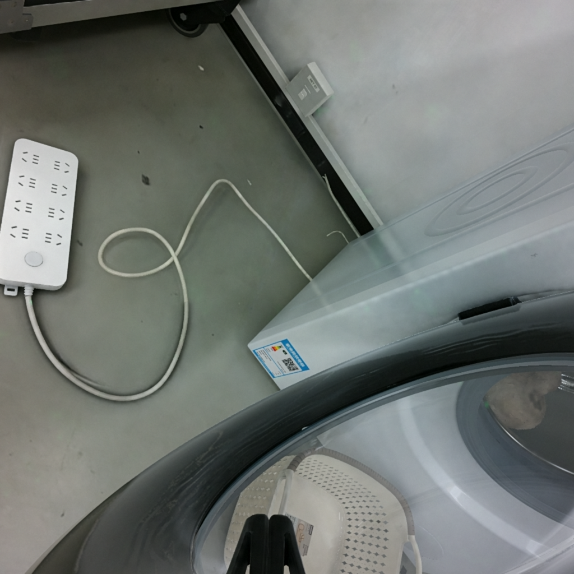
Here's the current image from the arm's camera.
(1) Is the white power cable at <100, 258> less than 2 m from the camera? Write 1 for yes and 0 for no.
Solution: 1
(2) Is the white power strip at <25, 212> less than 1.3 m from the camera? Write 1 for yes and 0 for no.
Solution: 1
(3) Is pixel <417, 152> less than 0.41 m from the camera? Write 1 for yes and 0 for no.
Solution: 0
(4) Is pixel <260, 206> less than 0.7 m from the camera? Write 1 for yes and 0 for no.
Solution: 0
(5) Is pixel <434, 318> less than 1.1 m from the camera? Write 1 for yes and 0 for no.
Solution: 1
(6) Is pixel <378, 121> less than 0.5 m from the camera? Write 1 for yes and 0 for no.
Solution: 0
